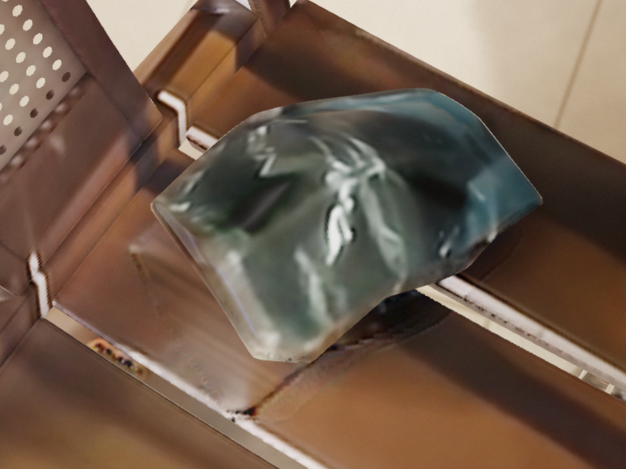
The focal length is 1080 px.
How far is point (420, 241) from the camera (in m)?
0.613
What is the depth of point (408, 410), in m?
0.663
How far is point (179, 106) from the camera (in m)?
0.704
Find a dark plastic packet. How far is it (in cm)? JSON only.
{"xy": [353, 181], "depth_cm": 59.5}
